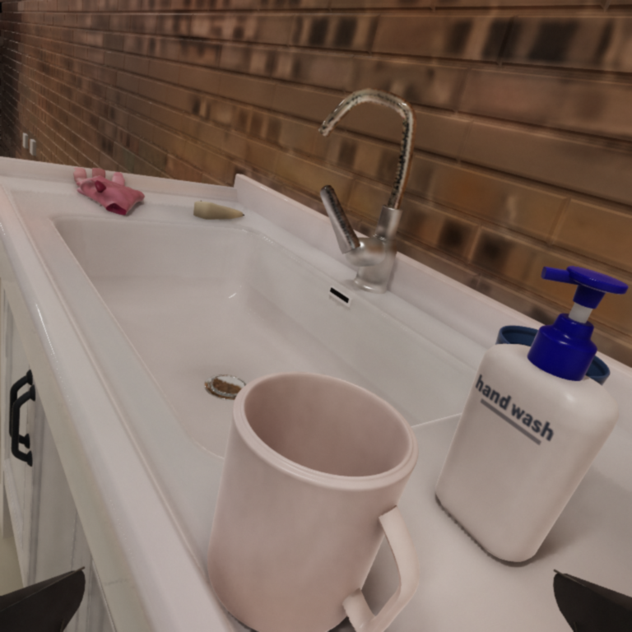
Input: What distance separates the pink glove seen at 118,203 from the camera? Round it.
Output: 30 inches or so.
Input: How far into the scene is the pale pink mug seen at 293,569, counting from the camera? Round it.
Output: Close to 8 inches.
Input: Please compute the straight-line distance between the pink glove seen at 118,203 and the pale pink mug seen at 293,569. Round it.
Output: 27 inches or so.
Input: What's the camera depth reading for the white pump bottle seen at 508,503? Round it.
Output: That's 11 inches.
